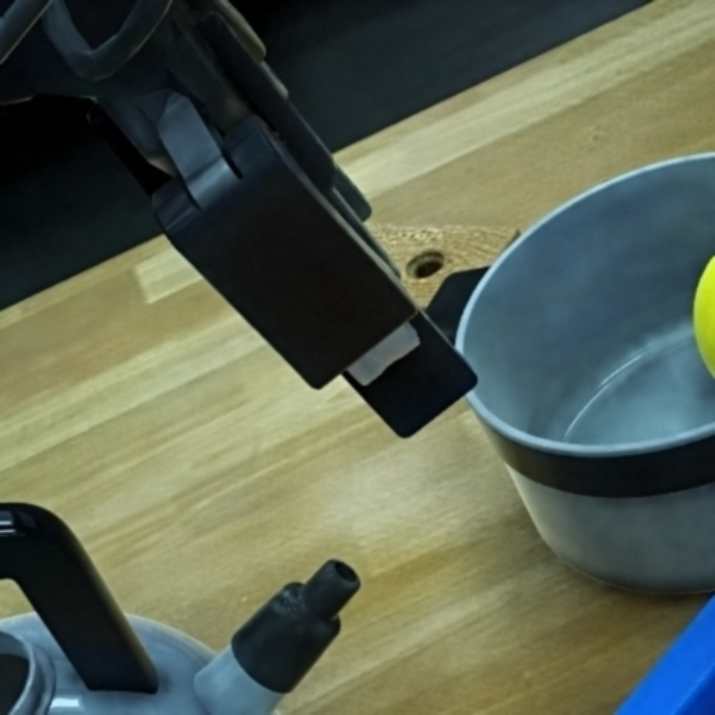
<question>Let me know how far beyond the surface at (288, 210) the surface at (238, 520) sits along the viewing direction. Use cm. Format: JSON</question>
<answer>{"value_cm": 32.9}</answer>
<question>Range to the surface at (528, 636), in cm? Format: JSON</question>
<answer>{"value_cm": 77.8}</answer>
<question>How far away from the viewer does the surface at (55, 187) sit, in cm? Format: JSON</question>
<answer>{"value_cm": 259.9}</answer>
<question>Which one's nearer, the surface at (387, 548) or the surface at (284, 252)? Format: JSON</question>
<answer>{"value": "surface at (284, 252)"}</answer>
